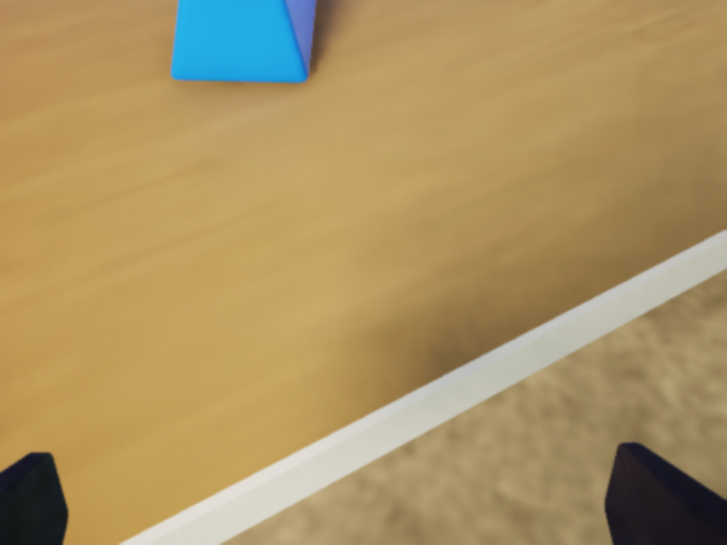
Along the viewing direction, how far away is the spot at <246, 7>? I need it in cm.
Looks like 28.6 cm.
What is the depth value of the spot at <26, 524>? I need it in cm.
Close to 9.6 cm.
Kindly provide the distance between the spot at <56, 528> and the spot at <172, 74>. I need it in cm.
I get 23.9 cm.
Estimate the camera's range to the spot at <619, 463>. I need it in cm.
Roughly 10.6 cm from the viewpoint.
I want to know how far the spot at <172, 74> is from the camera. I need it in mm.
Looks like 307 mm.
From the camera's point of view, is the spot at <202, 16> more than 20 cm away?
Yes.
